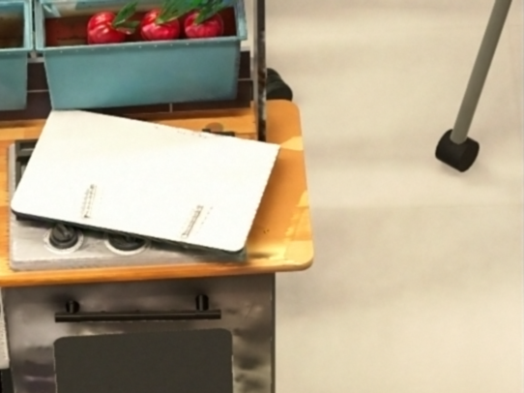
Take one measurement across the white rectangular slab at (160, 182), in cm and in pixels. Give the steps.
Physical size ~ 29.7 cm
Edges: (30, 159), (261, 201)
Size in the image = sqrt((261 - 30)**2 + (201 - 159)**2) = 235 px
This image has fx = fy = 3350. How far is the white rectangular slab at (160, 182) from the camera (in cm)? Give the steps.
Distance = focal length * physical size / size in the image = 3350 * 29.7 / 235 = 423.4 cm
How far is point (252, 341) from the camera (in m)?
4.213
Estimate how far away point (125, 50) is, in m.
4.151
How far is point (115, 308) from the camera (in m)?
4.164
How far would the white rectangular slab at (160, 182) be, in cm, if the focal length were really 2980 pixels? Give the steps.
Distance = focal length * physical size / size in the image = 2980 * 29.7 / 235 = 376.6 cm
